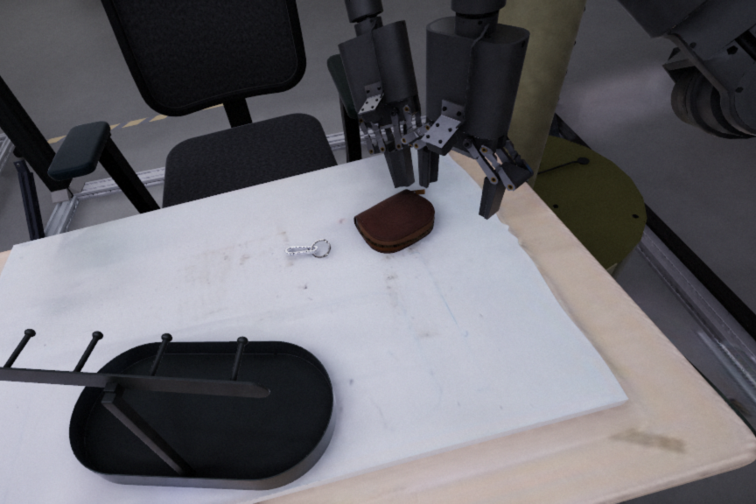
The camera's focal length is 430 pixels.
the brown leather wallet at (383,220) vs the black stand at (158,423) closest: The black stand.
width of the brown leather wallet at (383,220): 11.5 cm.
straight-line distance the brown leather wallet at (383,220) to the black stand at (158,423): 39.0 cm.
